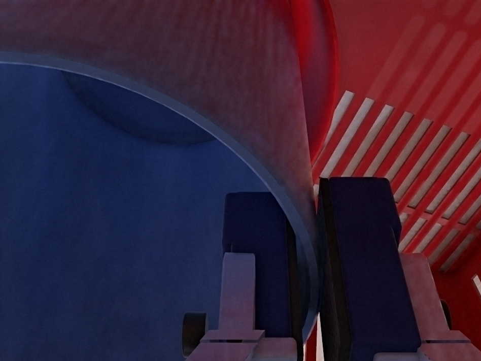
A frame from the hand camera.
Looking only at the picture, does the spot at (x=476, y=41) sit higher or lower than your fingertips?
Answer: higher
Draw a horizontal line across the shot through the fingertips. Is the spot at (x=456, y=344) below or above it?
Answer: below
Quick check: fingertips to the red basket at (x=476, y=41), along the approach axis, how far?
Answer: ~0.096 m
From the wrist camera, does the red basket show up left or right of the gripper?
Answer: right
